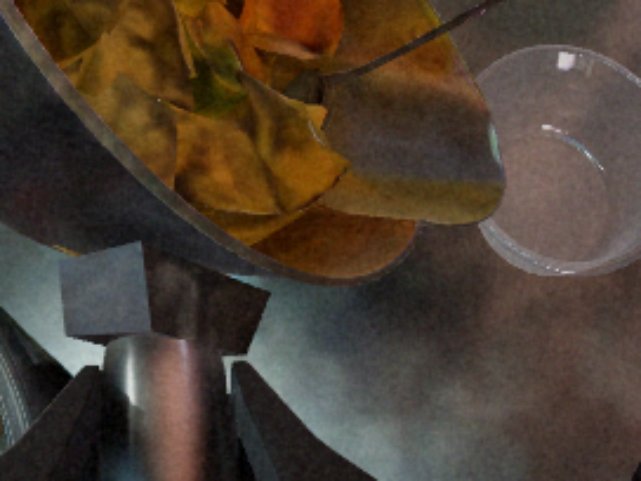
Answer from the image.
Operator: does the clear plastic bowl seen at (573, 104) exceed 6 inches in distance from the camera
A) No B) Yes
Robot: B
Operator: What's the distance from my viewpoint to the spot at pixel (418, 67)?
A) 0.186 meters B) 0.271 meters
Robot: B
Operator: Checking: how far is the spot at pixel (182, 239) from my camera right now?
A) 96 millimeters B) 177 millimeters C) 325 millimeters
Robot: A
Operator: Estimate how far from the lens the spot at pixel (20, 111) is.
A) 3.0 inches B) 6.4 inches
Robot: A
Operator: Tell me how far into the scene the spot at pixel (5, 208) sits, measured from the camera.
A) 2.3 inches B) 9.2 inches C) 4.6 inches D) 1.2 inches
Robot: C
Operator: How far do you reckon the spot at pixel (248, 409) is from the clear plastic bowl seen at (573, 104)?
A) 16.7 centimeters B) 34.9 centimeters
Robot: B
